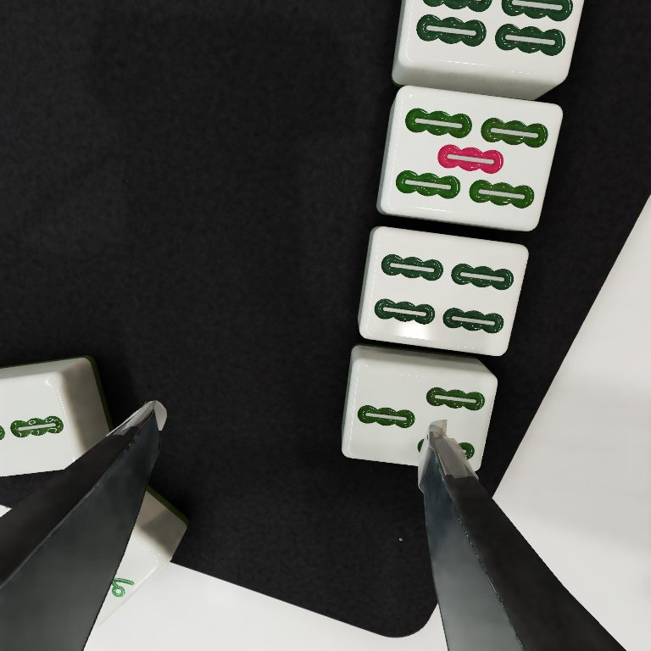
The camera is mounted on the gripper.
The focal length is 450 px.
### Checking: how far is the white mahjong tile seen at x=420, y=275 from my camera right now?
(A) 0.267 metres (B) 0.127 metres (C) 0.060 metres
(B)

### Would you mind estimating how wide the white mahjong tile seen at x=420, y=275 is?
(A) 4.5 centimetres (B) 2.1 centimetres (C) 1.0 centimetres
(A)

